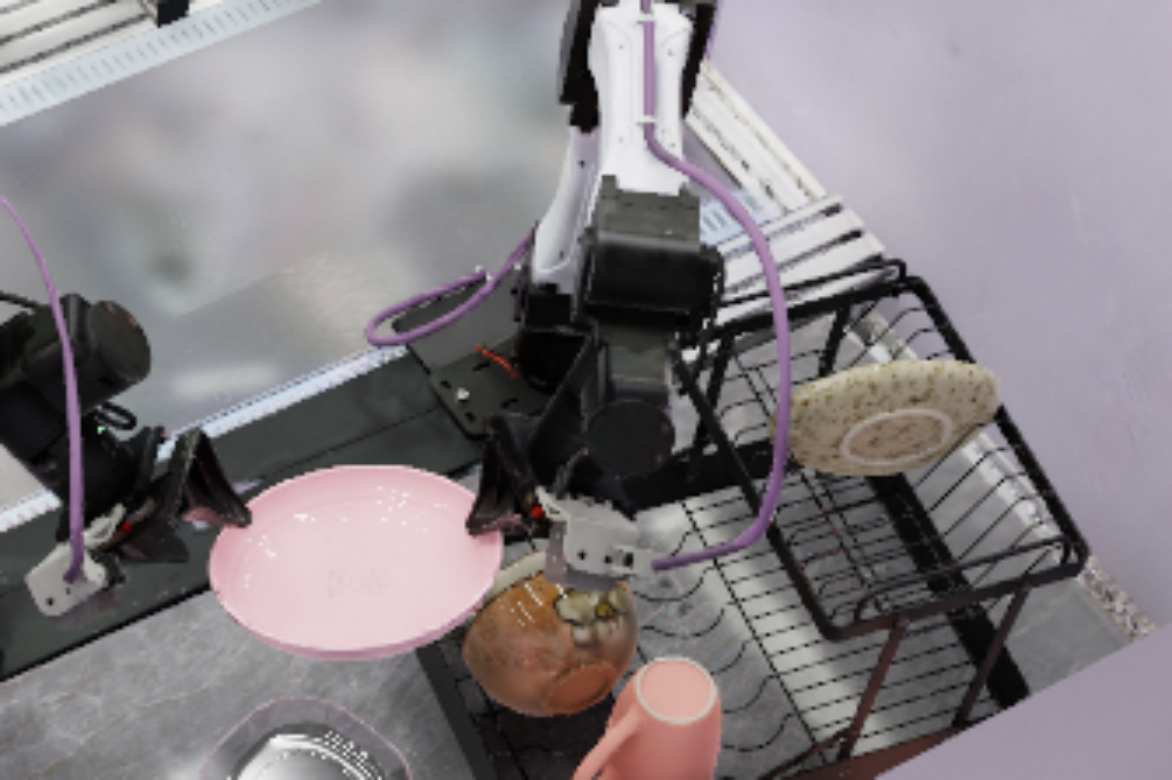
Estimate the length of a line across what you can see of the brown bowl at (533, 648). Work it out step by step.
Actual span ≈ 12.1 cm
Edges: (465, 634), (632, 655)
Span in pixels = √((632 − 465)² + (655 − 634)²) = 168 px
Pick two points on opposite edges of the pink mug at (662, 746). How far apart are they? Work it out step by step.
Actual span ≈ 8.7 cm
Edges: (610, 717), (713, 775)
Span in pixels = √((713 − 610)² + (775 − 717)²) = 118 px
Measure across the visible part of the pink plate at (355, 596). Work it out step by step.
Actual span ≈ 19.8 cm
Edges: (209, 563), (500, 563)
Span in pixels = 500 − 209 = 291 px
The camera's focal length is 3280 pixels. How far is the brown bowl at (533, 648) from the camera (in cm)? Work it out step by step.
Distance from the camera = focal length × actual span ÷ span in pixels = 3280 × 12.1 ÷ 168 = 236.2 cm
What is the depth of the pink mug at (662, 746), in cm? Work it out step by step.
Distance from the camera = focal length × actual span ÷ span in pixels = 3280 × 8.7 ÷ 118 = 241.8 cm
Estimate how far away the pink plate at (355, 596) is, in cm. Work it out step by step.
Distance from the camera = focal length × actual span ÷ span in pixels = 3280 × 19.8 ÷ 291 = 223.2 cm
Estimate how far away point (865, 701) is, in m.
2.29
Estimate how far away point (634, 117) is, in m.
2.12
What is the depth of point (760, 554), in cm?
250.3
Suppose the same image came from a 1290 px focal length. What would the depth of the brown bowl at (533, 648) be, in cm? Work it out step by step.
Distance from the camera = focal length × actual span ÷ span in pixels = 1290 × 12.1 ÷ 168 = 92.9 cm
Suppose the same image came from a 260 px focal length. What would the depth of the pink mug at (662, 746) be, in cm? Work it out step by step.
Distance from the camera = focal length × actual span ÷ span in pixels = 260 × 8.7 ÷ 118 = 19.2 cm
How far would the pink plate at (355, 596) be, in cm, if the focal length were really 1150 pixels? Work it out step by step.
Distance from the camera = focal length × actual span ÷ span in pixels = 1150 × 19.8 ÷ 291 = 78.2 cm
